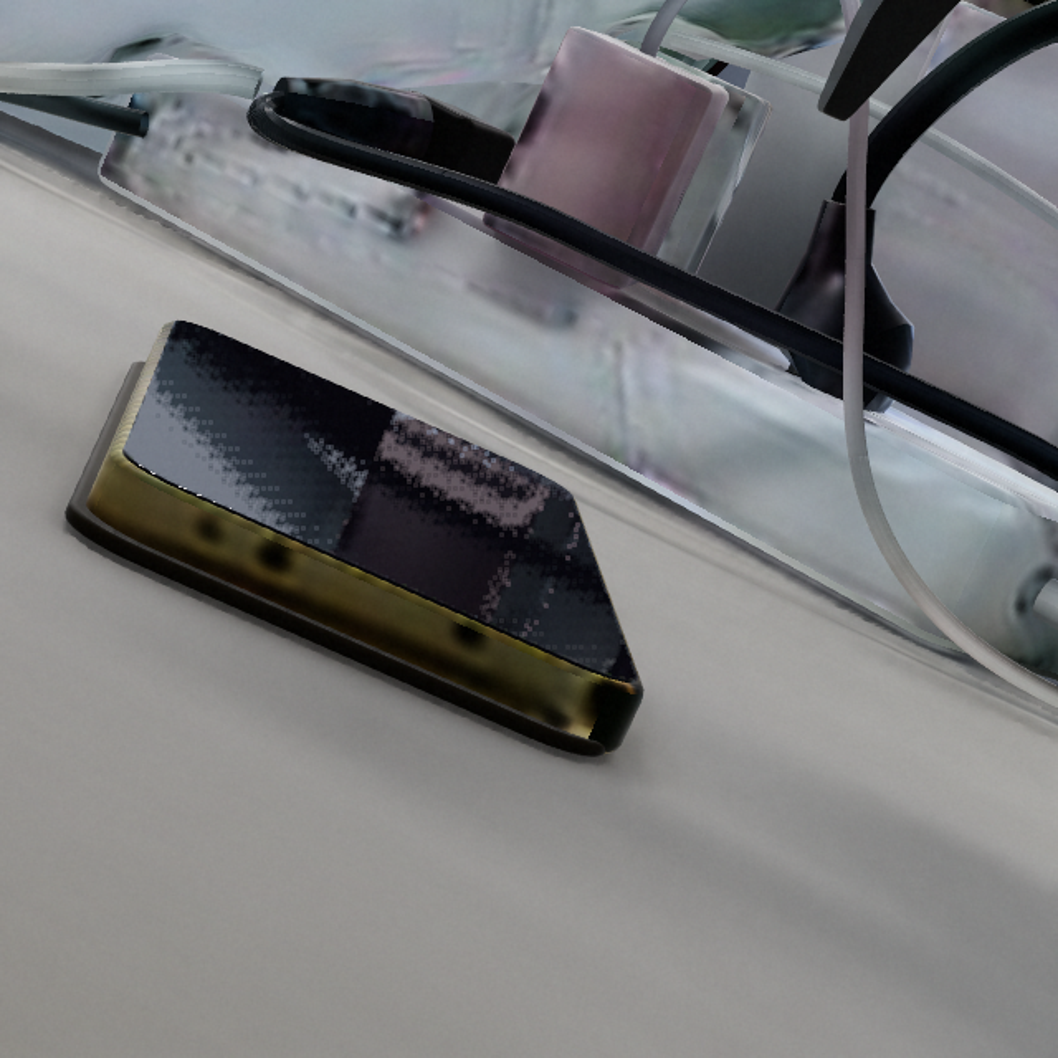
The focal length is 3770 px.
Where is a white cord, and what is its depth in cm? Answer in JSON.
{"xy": [126, 75], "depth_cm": 82.8}
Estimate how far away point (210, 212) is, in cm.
84.1
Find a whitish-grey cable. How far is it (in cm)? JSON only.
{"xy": [928, 607], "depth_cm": 69.4}
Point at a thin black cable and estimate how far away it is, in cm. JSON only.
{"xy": [376, 166], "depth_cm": 77.6}
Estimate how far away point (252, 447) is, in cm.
52.9
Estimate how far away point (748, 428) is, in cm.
75.6
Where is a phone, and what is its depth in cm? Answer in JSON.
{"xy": [424, 519], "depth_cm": 53.4}
